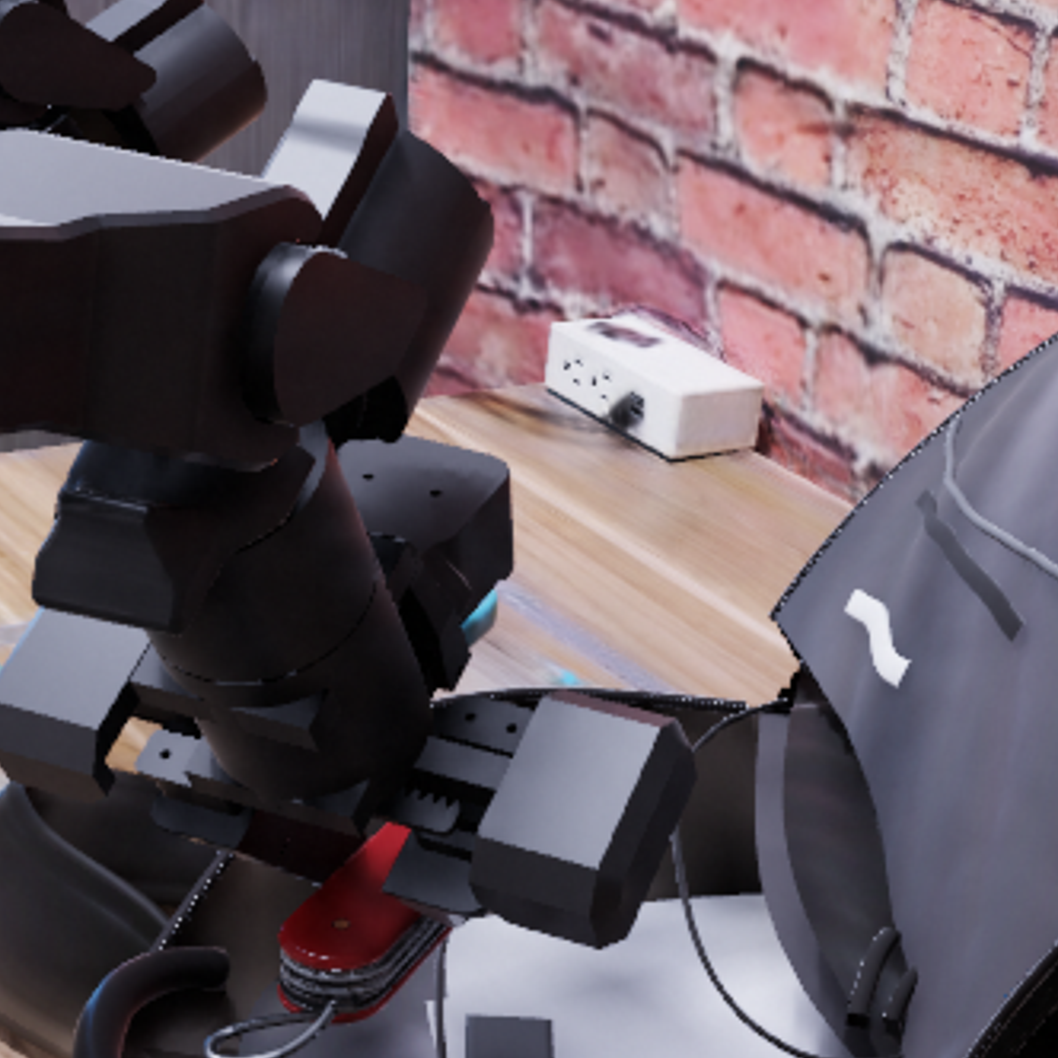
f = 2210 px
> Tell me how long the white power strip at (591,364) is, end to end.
approx. 158 millimeters
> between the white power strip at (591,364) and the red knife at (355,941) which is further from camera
the white power strip
